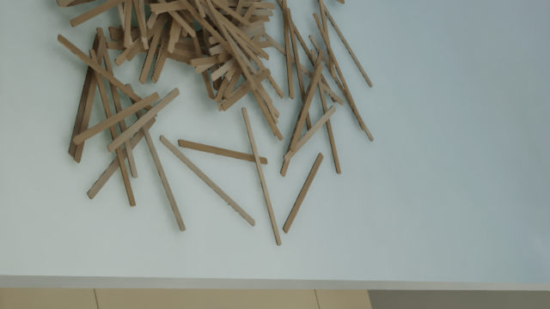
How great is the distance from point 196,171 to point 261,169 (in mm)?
82

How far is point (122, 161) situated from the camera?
0.998 metres

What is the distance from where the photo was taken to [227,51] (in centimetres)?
112.4

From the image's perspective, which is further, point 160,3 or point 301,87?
point 301,87

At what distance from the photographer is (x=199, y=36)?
3.699 ft

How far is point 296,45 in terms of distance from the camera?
1241 mm

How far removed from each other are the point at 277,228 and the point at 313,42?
0.212 metres

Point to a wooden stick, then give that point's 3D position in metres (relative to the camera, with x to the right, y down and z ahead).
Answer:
(284, 17), at (0.007, -0.113, 1.245)

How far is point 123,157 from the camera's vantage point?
3.282 feet

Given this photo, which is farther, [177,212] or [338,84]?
[338,84]

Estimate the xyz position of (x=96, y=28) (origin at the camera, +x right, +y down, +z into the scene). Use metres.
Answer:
(-0.121, -0.085, 1.027)

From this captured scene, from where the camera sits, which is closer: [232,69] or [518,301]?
[232,69]

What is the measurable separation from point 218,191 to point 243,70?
0.099 meters

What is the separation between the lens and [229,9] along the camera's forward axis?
45.02 inches

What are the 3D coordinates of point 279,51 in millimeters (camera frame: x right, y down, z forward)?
(4, -84, 1225)

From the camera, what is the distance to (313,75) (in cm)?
124.2

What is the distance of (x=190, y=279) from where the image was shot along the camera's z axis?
102.9 centimetres

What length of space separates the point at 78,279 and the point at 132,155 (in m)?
0.108
